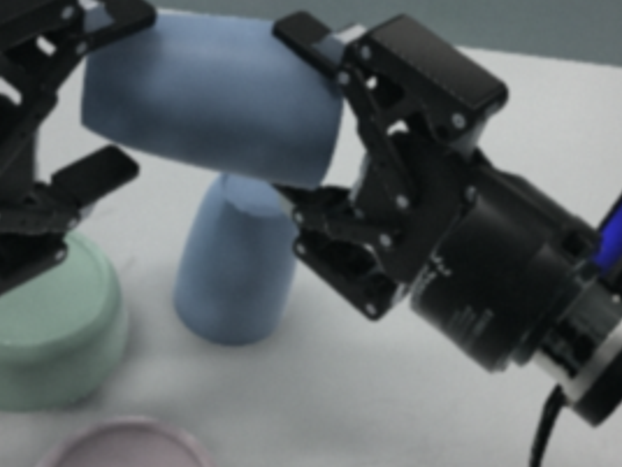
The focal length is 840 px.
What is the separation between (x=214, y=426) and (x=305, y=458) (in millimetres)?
57

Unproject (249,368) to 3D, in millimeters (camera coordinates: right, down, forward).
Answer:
(-38, 85, 535)

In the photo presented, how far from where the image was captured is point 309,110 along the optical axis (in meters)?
0.362

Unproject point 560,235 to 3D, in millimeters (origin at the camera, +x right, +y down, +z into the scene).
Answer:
(98, 1, 327)

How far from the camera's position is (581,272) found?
331mm

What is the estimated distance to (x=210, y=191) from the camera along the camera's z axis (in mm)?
488

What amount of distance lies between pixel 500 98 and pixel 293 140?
92 millimetres

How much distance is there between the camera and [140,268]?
1.858 feet

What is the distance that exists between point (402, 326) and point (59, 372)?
0.232m

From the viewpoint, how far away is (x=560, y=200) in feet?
2.334

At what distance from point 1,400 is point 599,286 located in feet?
1.071

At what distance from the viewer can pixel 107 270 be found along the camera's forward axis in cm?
50.1

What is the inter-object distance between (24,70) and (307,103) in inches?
4.50

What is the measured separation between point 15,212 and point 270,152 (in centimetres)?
10.8

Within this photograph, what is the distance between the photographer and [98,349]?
48.6cm

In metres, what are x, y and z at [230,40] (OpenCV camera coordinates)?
(-0.034, -0.083, 0.362)

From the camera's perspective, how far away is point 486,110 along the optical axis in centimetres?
32.0

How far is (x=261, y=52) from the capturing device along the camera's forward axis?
1.186ft
